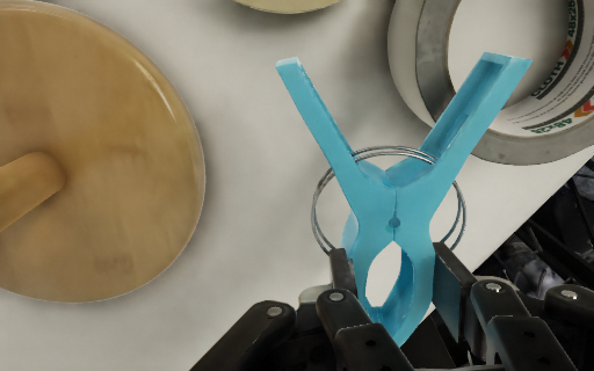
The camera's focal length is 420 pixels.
The estimated depth of the point at (117, 175) from the camera is 21.6 cm.
Looking at the blue clamp seen at (370, 228) and the point at (270, 348), the camera sits closer to the point at (270, 348).
Relative to the camera, the point at (377, 354) sits at a depth of 9.1 cm.
The point at (282, 161) is at a depth of 22.9 cm.
The estimated depth of the point at (163, 26) from the camera is 20.3 cm.
Measured from the camera, the point at (265, 20) is 20.2 cm away.
